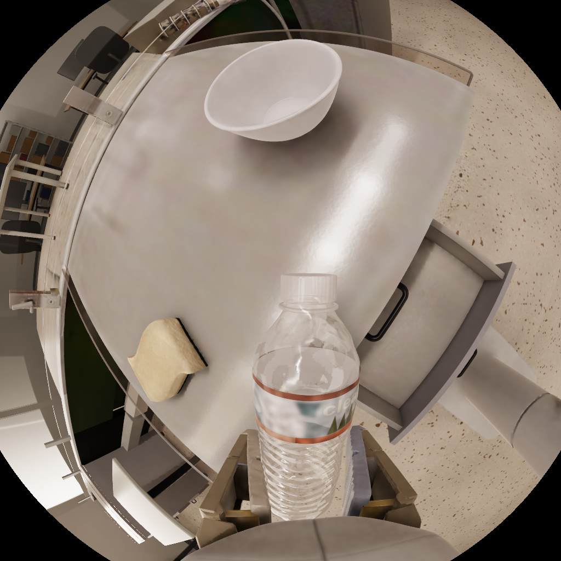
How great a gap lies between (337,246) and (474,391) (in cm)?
71.1

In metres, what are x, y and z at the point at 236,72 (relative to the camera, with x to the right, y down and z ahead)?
(-0.046, -0.217, 0.161)

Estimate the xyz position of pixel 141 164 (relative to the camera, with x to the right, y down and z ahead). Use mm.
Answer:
(-230, -193, 290)

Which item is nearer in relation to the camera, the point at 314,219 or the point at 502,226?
the point at 314,219

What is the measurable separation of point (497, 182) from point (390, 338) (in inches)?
39.22

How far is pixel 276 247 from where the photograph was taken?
0.204 meters

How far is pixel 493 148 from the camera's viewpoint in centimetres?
64.9

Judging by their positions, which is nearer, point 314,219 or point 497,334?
point 314,219

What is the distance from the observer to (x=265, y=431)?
10.6 cm

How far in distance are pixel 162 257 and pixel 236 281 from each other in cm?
11.7

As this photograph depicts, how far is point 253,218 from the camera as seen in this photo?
0.697 feet

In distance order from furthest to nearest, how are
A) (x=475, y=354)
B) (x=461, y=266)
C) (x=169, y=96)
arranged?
(x=461, y=266)
(x=475, y=354)
(x=169, y=96)

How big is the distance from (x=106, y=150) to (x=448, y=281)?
3.148ft

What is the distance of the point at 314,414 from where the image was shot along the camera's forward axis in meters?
0.093

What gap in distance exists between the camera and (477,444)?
0.648 m

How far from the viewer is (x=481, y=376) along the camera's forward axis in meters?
0.447

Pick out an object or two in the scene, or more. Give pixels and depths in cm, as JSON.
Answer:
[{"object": "black handle", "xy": [401, 301], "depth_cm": 28.0}, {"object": "yellow sponge", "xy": [158, 377], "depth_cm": 22.1}, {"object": "water bottle", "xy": [325, 358], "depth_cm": 9.8}, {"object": "white bowl", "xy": [296, 104], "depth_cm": 19.2}]

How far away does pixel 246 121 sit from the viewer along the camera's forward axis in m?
0.194
